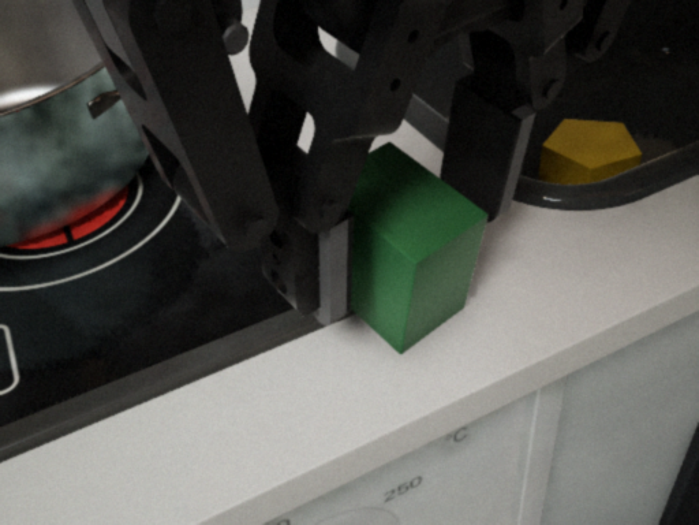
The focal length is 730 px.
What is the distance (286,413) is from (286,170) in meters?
0.073

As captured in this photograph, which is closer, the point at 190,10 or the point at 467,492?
the point at 190,10

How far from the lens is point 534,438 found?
23.3cm

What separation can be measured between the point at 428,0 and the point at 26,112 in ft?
0.466

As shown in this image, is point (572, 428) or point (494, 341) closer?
point (494, 341)

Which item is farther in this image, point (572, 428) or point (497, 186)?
point (572, 428)

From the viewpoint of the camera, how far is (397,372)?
19.8cm

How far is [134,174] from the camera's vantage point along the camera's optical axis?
26.2cm

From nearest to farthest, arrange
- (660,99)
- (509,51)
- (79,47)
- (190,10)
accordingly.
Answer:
(190,10), (509,51), (79,47), (660,99)

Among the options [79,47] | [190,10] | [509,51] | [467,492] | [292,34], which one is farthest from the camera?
[79,47]

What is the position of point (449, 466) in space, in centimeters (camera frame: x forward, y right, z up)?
(22.8, 3.1, -6.3)

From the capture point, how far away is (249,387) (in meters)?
0.198

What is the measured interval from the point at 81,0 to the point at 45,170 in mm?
132

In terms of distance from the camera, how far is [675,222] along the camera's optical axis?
9.26 inches

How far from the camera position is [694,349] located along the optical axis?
10.20 inches

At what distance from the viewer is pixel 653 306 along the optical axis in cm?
20.9

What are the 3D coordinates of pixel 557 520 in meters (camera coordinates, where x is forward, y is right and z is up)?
(0.293, 0.083, -0.103)

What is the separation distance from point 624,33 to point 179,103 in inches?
15.19

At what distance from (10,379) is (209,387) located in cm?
5.5

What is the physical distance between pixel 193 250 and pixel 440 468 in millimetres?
103

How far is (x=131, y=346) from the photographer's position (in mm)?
207

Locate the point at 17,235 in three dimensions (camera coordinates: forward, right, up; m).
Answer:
(0.237, -0.107, 0.009)

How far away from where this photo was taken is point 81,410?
0.191 m
